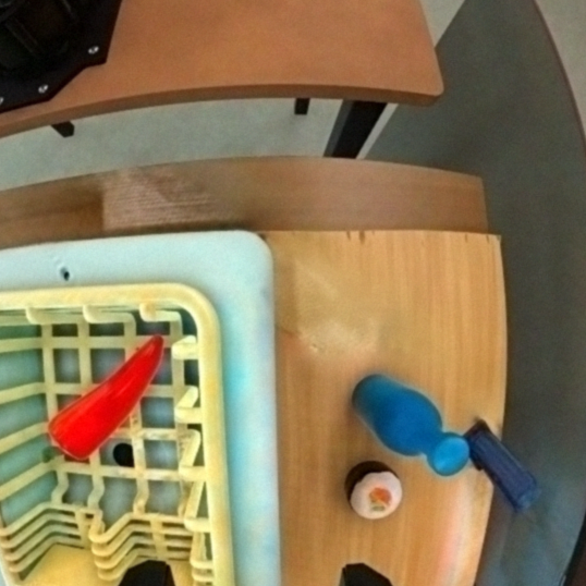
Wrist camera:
Query: In terms of distance from the camera, by what margin does the surface at (427, 204) exceed the blue bottle located at (400, 423)?
Result: Approximately 98 millimeters.
Query: In terms of distance from the camera, by what margin does the red pepper located at (76, 429) exceed the surface at (215, 532)?
Result: Approximately 23 millimeters.
Query: In terms of distance from the camera, by what margin does the surface at (423, 89) exceed the surface at (202, 336)?
Result: Approximately 135 millimeters.
Query: Tell me which of the surface at (137, 99) and the surface at (219, 340) sits nearer to the lens.
Result: The surface at (219, 340).
Query: Could you work out the distance between the yellow dish rack located at (85, 575) and the blue bottle located at (400, 423)?
Result: Approximately 186 millimeters.
